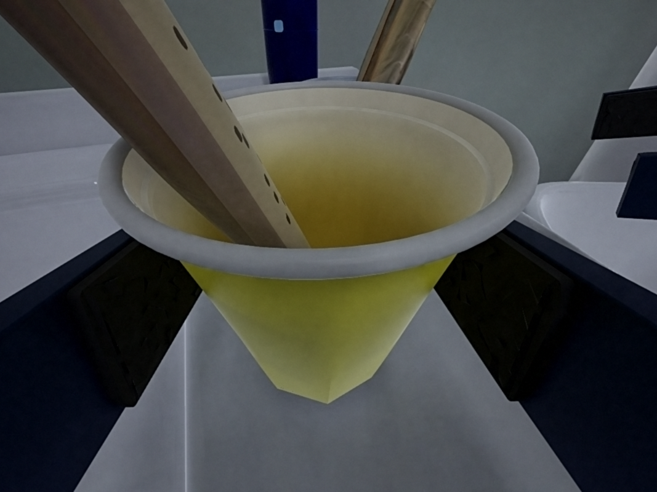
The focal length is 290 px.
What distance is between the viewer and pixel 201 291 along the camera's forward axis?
7.9 cm

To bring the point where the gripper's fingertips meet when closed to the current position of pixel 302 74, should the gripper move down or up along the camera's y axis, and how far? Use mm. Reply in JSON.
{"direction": "up", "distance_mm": 142}

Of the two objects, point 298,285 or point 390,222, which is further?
point 390,222

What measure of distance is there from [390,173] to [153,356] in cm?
7.5

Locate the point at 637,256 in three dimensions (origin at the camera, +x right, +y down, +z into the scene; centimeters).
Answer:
(83.3, 3.0, 82.9)

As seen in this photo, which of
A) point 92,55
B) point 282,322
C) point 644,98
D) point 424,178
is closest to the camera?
point 92,55

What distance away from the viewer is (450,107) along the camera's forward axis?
0.067 meters

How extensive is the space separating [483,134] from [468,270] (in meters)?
0.028

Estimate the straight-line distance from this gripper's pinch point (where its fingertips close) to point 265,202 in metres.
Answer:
0.050

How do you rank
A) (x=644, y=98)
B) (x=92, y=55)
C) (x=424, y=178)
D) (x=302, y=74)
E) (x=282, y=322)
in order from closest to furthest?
(x=92, y=55) < (x=282, y=322) < (x=424, y=178) < (x=644, y=98) < (x=302, y=74)

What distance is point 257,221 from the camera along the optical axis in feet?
0.135

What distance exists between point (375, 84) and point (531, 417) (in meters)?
0.081

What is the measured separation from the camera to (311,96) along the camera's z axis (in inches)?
3.25

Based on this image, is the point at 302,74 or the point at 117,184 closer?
the point at 117,184

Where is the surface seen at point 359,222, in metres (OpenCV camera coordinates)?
(0.011, -0.008, 0.100)

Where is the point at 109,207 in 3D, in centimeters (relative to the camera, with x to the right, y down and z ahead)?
(-2.8, -0.5, 3.5)

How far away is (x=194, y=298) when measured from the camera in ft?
0.245

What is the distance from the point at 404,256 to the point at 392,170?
0.202ft

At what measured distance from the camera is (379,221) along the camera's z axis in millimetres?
95

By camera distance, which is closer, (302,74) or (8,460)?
(8,460)

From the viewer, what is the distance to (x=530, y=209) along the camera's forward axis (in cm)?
40.2

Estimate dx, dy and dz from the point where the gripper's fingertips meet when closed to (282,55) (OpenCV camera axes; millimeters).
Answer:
(-35, -155, 147)

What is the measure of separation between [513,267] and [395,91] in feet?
0.176

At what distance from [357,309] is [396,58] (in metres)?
0.189

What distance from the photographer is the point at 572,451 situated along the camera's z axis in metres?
0.042

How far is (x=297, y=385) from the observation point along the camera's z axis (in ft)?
0.268

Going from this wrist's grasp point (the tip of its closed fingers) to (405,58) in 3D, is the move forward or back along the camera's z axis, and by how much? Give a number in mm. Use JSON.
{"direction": "forward", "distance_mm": 87}
